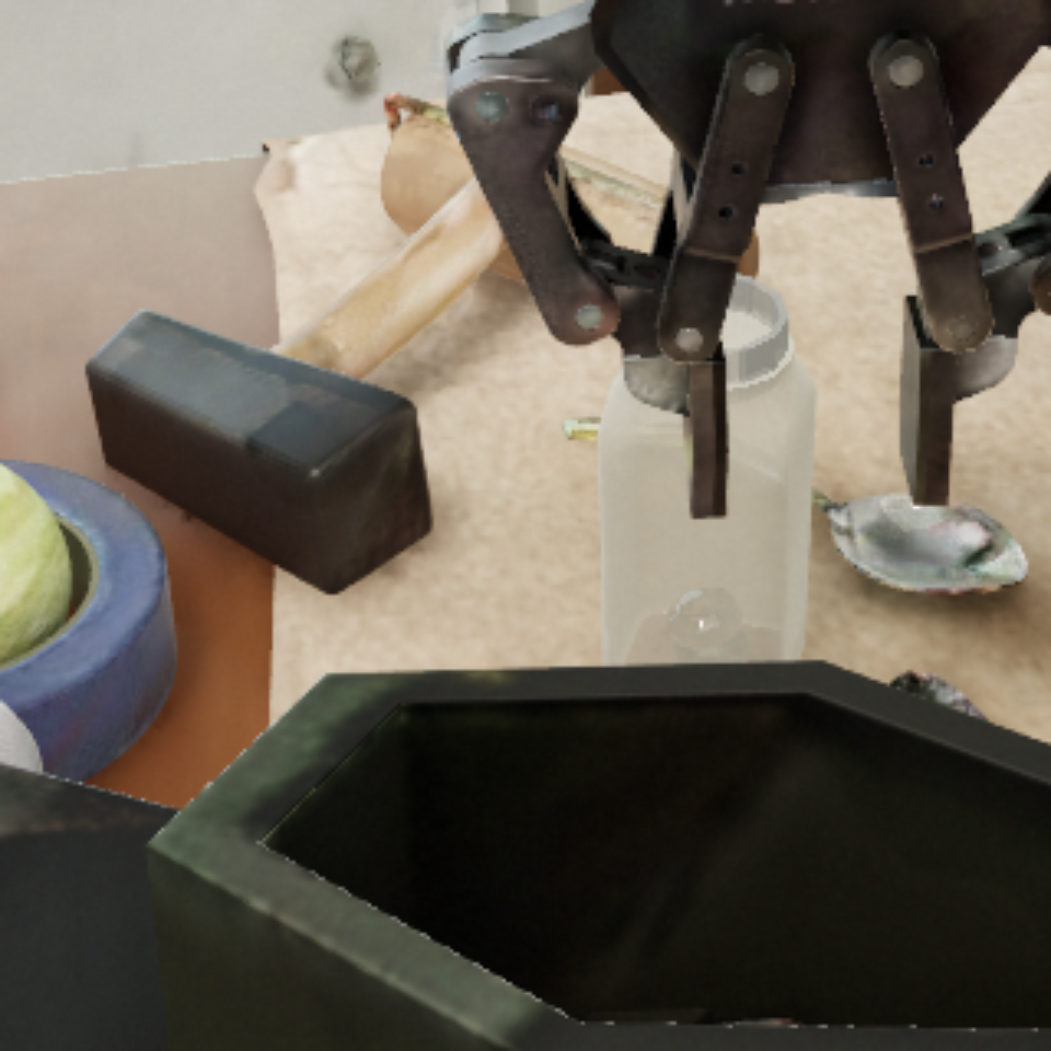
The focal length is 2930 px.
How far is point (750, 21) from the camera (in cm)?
51.5
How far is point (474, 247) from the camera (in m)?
0.80
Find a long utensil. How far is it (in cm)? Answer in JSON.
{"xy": [963, 533], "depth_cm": 74.3}
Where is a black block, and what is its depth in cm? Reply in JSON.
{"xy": [356, 461], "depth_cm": 72.0}
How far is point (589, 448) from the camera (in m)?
0.79
